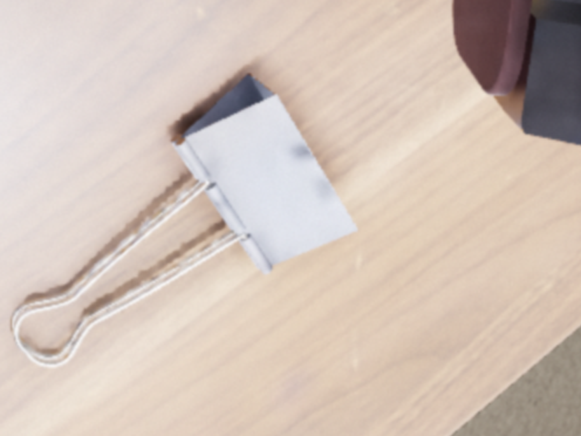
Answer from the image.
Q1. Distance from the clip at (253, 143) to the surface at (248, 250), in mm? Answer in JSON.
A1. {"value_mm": 35}

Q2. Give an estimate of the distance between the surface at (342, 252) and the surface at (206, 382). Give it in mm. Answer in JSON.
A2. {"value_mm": 61}

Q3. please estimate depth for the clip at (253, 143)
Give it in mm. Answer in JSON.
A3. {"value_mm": 256}

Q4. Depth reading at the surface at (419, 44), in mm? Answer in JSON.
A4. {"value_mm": 291}

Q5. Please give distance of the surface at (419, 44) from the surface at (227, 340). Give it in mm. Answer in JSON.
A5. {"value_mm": 112}

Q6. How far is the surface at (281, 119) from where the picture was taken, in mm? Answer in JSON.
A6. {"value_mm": 252}

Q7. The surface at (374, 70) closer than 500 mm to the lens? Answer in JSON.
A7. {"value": true}

